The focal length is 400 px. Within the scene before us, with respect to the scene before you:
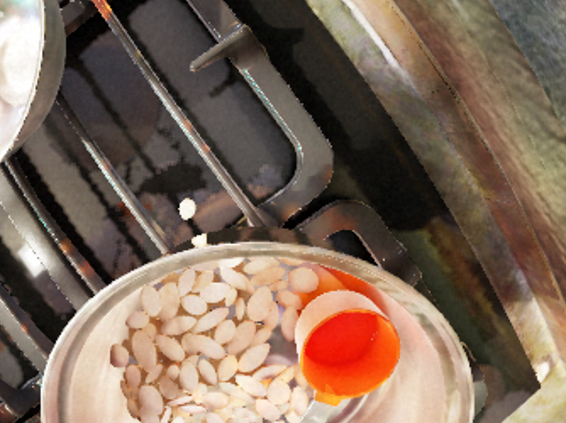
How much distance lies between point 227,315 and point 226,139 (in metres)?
0.116

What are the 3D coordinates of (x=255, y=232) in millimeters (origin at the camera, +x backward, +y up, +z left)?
(-185, -10, 13)

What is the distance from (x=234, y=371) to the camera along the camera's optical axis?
217 millimetres

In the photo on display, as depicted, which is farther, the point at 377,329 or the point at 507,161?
the point at 377,329

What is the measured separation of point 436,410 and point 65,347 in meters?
0.162

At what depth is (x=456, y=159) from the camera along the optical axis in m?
0.287

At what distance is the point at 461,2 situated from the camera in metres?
0.107

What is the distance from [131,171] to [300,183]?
117 millimetres

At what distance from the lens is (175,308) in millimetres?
208

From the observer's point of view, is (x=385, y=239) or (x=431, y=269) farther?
(x=431, y=269)

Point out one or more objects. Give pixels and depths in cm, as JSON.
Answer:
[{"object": "shiny metal bowl", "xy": [5, 87], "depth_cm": 20.0}, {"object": "orange cup", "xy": [349, 327], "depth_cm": 22.7}]

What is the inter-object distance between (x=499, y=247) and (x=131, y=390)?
29.1 centimetres

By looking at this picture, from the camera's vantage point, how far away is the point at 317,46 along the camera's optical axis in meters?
0.263

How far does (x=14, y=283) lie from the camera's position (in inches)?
10.45

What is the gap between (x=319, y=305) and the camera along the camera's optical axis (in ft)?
0.685

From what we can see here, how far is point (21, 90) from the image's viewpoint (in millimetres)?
200

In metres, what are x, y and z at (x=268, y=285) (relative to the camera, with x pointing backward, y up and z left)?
(-0.222, -0.041, 0.008)
